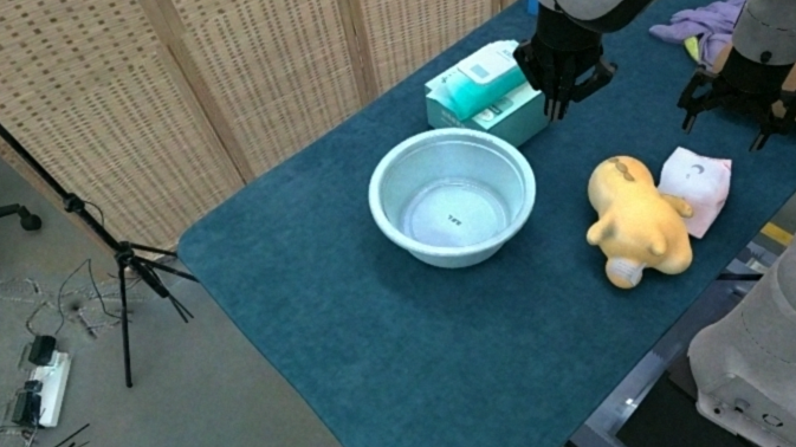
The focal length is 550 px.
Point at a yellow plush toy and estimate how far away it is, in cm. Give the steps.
Position in the image: (627, 221)
Endpoints: (639, 281), (641, 163)
Span in pixels = √((641 - 639)² + (281 - 163)²) = 118 px
True span ≈ 18.4 cm
Depth = focal length × true span / span in pixels = 550 × 18.4 / 118 = 85.8 cm
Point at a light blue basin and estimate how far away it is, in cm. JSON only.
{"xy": [447, 172], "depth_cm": 96.3}
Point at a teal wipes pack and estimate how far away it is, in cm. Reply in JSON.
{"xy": [503, 73], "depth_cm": 91.9}
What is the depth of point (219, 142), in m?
1.60
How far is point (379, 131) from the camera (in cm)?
106.2
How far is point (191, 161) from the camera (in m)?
1.60
